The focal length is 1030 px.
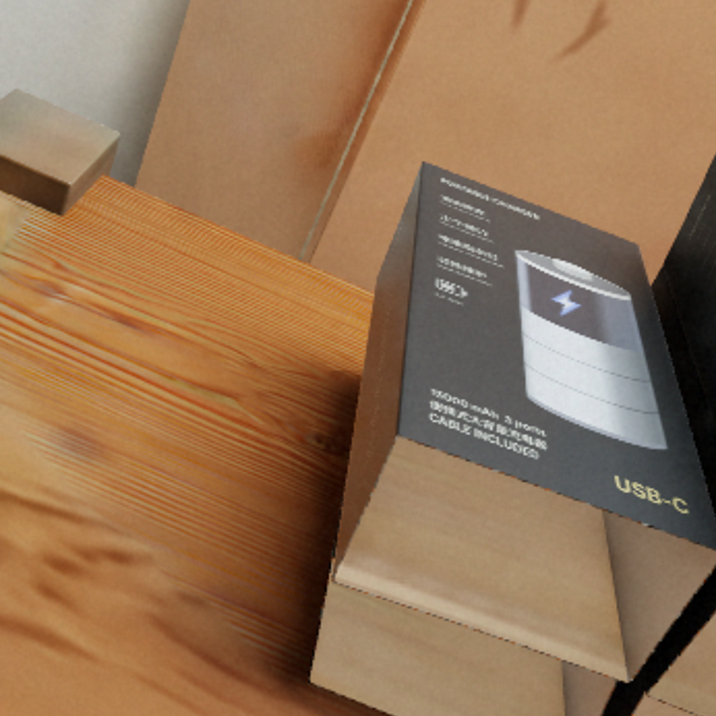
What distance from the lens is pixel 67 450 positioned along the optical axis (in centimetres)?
39.8

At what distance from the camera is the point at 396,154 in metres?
1.051

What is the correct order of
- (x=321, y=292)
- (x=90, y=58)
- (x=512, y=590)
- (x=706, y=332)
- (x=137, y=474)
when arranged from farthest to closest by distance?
(x=90, y=58) > (x=321, y=292) > (x=137, y=474) > (x=706, y=332) > (x=512, y=590)

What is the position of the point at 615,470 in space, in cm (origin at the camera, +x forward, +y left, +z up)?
(31.2, -7.6, -3.3)

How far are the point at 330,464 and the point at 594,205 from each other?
2.231 ft

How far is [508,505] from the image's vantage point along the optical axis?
0.376 meters

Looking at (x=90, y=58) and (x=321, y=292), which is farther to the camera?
(x=90, y=58)

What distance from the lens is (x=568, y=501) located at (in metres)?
0.393

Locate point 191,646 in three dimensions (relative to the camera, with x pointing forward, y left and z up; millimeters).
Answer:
(353, 57, -99)

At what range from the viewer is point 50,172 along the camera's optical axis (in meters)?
0.506

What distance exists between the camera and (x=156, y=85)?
1.592 metres

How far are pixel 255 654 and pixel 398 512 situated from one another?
0.237ft

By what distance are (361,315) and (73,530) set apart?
22.8cm

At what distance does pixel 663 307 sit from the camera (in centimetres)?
43.0

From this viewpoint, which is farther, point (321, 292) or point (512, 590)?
point (321, 292)

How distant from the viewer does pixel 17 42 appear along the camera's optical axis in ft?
4.565

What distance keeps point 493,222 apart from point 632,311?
63mm

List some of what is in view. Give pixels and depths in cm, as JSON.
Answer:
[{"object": "box", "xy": [458, 443], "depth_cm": 29.2}]
